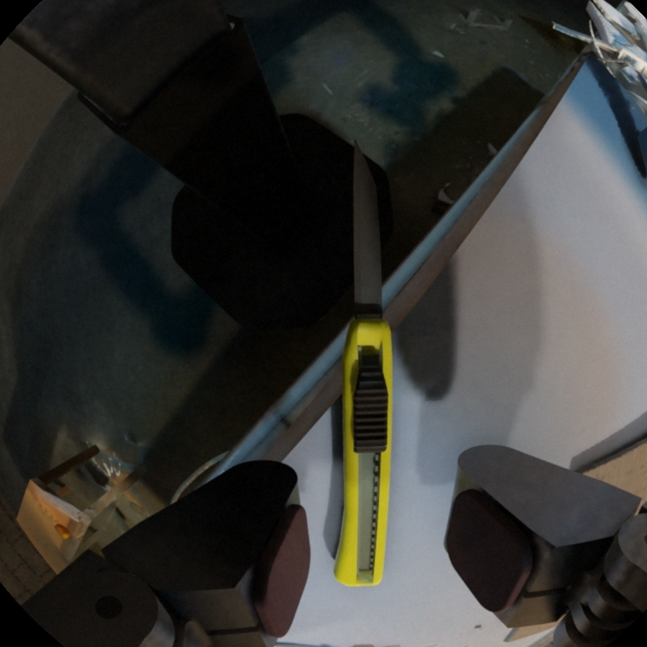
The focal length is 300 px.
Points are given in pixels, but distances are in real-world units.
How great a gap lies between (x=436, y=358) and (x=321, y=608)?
0.488ft

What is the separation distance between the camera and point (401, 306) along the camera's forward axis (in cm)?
11.3

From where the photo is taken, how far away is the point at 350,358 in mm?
86

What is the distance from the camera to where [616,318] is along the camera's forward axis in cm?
9.0

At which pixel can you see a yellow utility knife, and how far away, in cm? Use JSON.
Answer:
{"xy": [367, 399], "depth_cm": 8.4}

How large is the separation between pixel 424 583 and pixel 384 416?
113 mm

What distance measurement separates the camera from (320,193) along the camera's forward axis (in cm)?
66.0

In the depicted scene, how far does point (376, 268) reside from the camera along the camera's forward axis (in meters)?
0.09

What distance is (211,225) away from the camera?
0.68 m

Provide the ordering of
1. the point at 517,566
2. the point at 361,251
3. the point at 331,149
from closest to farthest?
the point at 517,566 < the point at 361,251 < the point at 331,149

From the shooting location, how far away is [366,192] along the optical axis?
0.09 m

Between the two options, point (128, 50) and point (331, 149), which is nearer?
point (128, 50)

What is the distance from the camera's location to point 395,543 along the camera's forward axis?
10.2 centimetres

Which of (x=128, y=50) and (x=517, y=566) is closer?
(x=517, y=566)

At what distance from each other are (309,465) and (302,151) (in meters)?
0.74

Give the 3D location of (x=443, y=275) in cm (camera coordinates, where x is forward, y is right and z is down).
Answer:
(9.3, 4.0, -1.6)

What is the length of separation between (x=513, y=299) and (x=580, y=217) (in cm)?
5.6

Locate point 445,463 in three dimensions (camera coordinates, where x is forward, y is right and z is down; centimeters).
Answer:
(9.8, 4.6, 5.4)
